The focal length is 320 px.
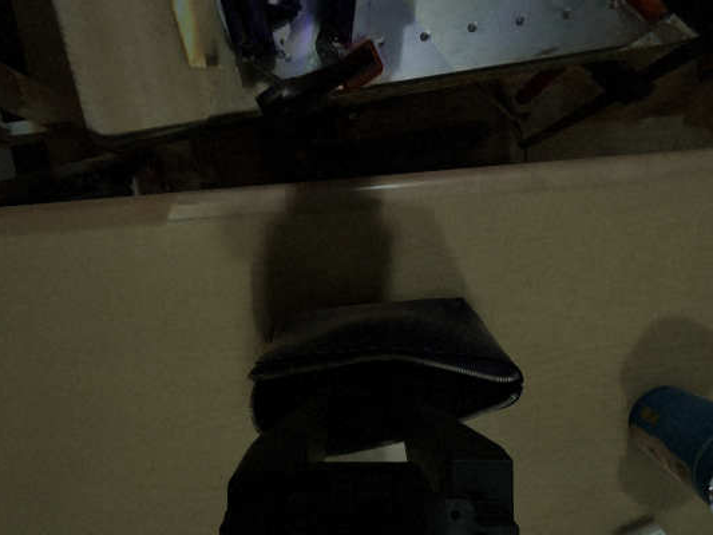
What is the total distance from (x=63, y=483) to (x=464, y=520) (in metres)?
0.413

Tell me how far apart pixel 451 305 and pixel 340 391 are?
4.61 inches

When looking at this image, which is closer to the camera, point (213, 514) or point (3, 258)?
point (3, 258)

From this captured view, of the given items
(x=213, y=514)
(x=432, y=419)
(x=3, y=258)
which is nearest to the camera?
(x=432, y=419)

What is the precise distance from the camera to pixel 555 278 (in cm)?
30.4

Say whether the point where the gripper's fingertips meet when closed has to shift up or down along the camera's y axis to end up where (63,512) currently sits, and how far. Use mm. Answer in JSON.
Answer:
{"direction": "down", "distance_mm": 174}

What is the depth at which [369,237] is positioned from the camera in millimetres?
290

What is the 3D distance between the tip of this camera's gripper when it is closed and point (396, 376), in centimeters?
11.2

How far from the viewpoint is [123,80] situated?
277mm

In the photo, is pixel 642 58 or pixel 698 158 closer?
pixel 698 158

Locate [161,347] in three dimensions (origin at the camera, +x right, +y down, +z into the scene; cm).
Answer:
(-18.2, 7.4, 29.4)

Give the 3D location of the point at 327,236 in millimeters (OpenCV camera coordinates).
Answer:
(-27, -28, 288)

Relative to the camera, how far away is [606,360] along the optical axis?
0.318 m

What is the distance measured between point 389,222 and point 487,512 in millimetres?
227

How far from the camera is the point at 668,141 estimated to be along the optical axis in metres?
1.061

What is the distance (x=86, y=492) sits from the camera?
1.019ft

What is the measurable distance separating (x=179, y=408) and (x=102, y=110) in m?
0.281

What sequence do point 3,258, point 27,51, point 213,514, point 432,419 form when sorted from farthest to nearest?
1. point 27,51
2. point 213,514
3. point 3,258
4. point 432,419

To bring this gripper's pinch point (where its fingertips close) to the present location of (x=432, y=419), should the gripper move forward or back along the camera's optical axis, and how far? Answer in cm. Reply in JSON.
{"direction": "back", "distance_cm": 4.9}

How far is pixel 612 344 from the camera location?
12.45 inches

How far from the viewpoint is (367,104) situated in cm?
35.6

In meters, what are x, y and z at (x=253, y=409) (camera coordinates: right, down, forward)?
(-0.072, 0.100, 0.223)

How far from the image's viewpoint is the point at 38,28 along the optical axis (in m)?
0.922

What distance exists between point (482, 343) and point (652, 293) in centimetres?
22.6

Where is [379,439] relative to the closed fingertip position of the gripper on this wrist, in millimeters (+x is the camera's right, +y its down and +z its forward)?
(9, 31, 8)

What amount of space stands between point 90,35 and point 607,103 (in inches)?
21.53
